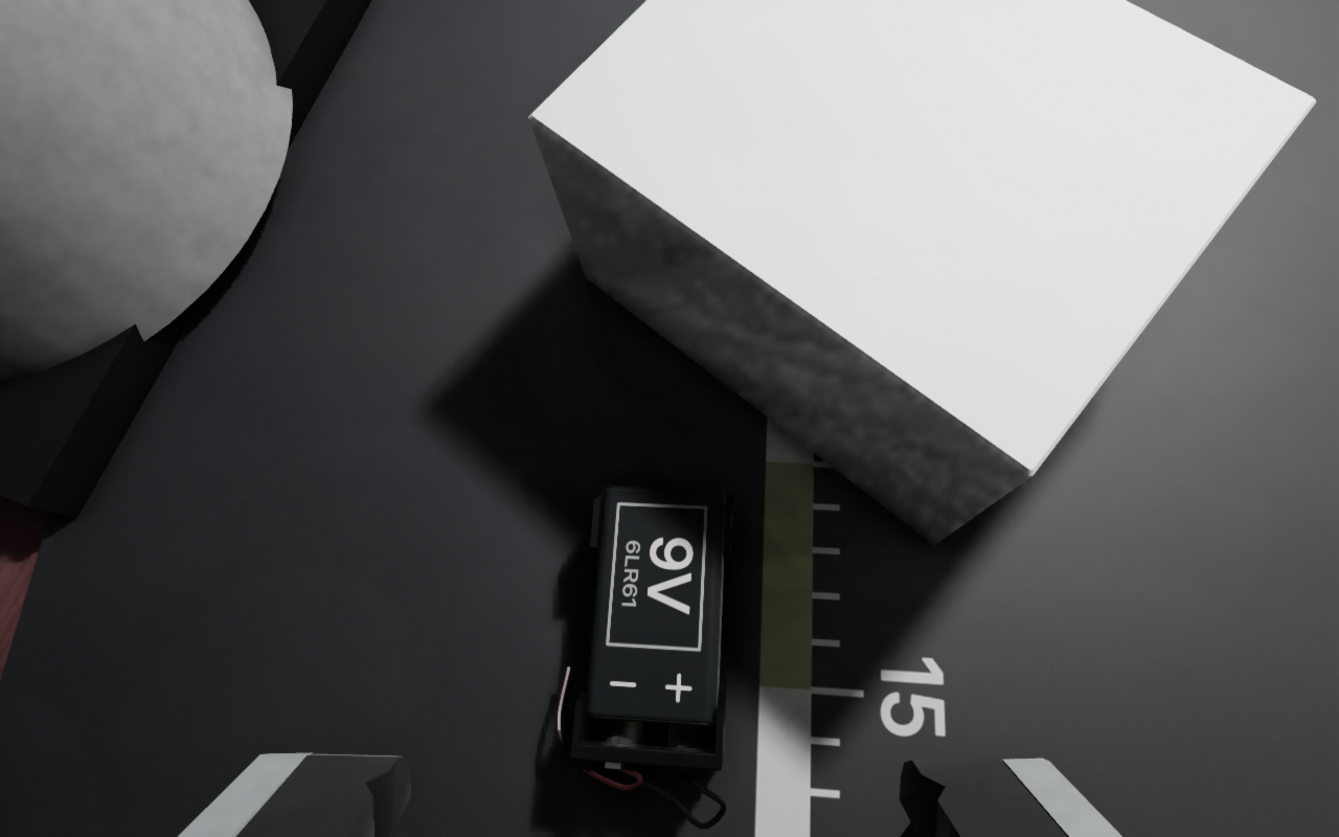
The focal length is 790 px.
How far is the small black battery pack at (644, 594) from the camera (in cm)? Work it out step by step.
Real span ~ 5.7 cm
Endpoints: (640, 785), (647, 487)
Span in pixels = sqrt((647 - 640)**2 + (785 - 487)**2) = 298 px
Depth = focal length * real span / span in pixels = 790 * 5.7 / 298 = 15.1 cm
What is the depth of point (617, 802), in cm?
16.6
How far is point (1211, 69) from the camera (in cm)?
13.5
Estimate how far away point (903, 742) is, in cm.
16.4
